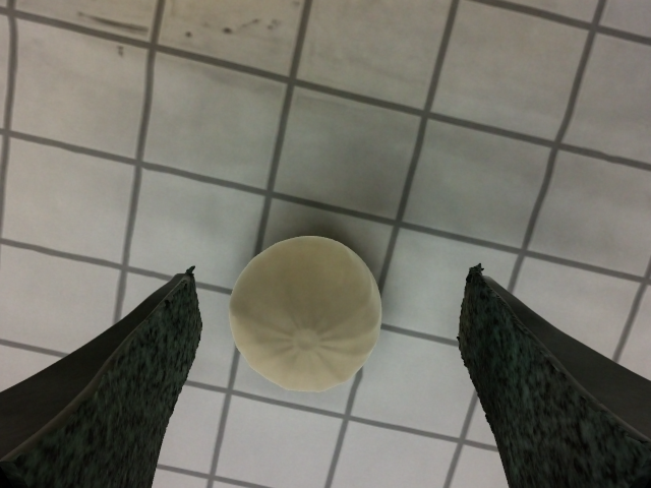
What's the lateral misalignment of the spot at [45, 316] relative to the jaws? Estimate: 10.8 cm to the left.
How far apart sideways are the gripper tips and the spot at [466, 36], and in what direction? Looks like 4.6 cm to the right.
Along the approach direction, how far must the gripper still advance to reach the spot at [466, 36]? 6.0 cm in the pointing direction.
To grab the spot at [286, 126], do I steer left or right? left
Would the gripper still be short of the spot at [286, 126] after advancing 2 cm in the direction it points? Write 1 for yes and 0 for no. 1
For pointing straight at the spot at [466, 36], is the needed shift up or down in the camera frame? Needs to go up.
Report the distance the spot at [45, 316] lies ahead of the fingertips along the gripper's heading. Around 2.9 cm to go.
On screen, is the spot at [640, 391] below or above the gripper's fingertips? The spot at [640, 391] appears below the gripper's fingertips in the image.
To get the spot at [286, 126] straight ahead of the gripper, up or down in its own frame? You'd move up.
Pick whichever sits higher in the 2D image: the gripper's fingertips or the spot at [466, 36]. In the 2D image, the spot at [466, 36] appears higher than the gripper's fingertips.
